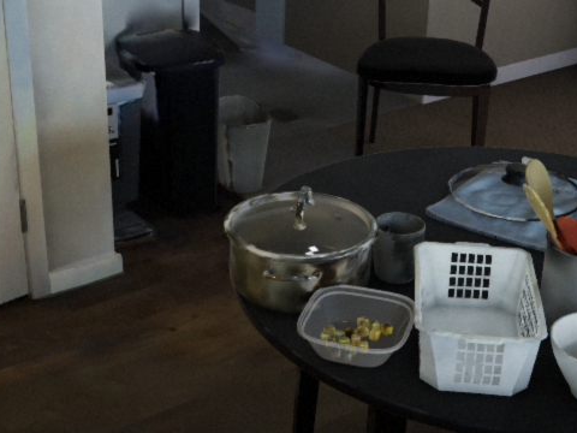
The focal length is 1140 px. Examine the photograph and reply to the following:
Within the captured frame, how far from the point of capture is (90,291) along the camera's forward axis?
3434 mm

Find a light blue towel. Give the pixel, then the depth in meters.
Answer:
(536, 241), 2.106 meters

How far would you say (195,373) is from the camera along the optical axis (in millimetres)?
3054

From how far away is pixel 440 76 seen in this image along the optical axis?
3.86 meters

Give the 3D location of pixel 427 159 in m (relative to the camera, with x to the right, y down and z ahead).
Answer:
(0.302, -0.124, 2.463)

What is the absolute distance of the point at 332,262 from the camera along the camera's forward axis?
182.6 cm

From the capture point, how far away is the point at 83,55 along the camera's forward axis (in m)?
3.21

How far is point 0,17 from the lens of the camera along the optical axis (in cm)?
300.4

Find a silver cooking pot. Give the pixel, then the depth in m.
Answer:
(255, 285), 1.865 m

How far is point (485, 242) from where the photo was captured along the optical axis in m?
2.12

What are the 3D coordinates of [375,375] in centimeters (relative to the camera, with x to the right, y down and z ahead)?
(13.1, 24.0, 171.1)

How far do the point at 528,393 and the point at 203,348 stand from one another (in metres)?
1.61

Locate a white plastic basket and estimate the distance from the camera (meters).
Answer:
(469, 327), 1.833 meters

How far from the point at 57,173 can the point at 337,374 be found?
1.79m

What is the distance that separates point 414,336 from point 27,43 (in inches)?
66.29

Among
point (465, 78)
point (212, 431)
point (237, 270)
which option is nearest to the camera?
point (237, 270)

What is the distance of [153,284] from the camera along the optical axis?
348.1 centimetres

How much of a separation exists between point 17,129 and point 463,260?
1565 mm

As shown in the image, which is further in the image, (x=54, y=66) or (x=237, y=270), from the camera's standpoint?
(x=54, y=66)

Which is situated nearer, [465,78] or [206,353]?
[206,353]
